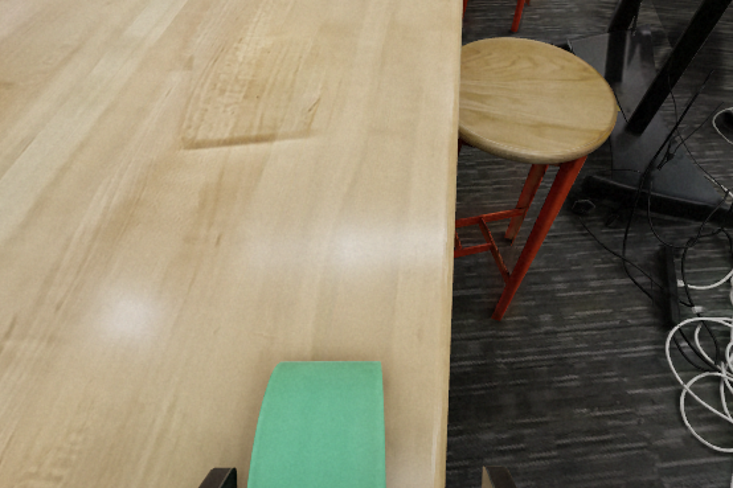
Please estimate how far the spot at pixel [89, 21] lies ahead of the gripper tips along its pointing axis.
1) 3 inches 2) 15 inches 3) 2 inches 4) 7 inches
4
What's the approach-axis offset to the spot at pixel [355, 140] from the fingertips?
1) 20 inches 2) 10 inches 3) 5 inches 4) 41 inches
3
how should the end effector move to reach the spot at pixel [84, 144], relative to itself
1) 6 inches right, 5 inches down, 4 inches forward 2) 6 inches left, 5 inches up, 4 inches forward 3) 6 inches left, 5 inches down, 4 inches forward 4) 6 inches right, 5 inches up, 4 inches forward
2
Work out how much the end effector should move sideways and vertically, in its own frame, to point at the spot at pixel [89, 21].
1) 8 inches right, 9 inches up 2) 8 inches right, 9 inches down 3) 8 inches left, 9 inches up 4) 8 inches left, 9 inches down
3
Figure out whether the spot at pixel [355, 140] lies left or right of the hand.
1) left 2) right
1
